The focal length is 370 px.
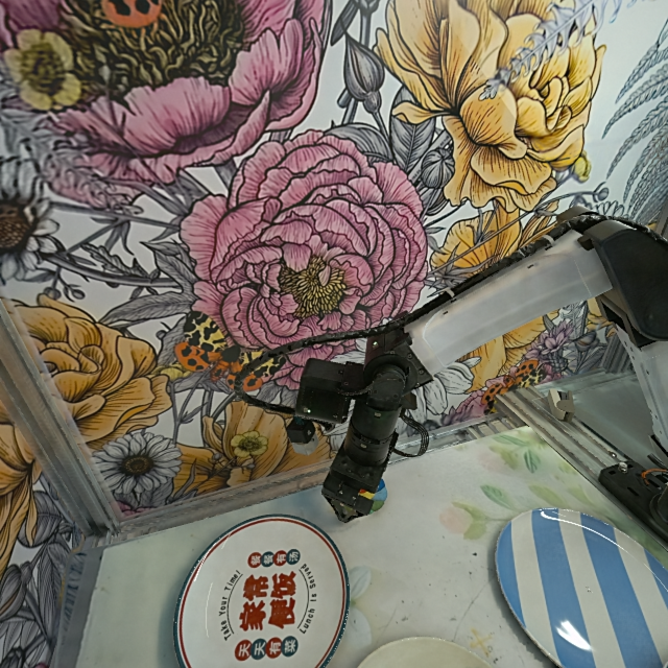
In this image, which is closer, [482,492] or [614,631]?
[614,631]

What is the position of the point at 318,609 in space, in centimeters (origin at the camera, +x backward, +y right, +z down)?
(-42.4, -1.7, 31.6)

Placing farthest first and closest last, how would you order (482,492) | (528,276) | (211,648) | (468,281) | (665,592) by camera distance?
(482,492) → (665,592) → (211,648) → (468,281) → (528,276)

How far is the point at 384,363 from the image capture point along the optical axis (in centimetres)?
38.6

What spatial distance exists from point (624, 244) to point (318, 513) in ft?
1.587

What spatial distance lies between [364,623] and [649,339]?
0.417 meters

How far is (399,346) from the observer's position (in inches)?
14.73

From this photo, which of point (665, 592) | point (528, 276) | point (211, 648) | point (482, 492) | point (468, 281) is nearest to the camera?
point (528, 276)

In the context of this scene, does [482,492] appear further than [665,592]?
Yes

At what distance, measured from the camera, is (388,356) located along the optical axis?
38.1 centimetres

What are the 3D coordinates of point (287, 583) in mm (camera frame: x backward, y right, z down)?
(-451, -57, 306)

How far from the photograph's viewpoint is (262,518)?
50.9 centimetres

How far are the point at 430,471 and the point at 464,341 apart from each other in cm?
30.9

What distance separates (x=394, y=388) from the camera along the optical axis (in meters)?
0.383

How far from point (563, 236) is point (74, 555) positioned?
702 mm

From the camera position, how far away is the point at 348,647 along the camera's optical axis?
399 millimetres

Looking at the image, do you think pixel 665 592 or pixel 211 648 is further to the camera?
pixel 665 592

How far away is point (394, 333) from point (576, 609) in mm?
372

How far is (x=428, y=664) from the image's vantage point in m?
0.373

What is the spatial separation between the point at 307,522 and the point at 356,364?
23.0 centimetres

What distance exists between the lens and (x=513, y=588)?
1.426 ft

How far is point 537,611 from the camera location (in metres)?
0.415

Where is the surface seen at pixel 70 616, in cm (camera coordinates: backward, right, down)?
(-43.8, -31.3, 33.5)
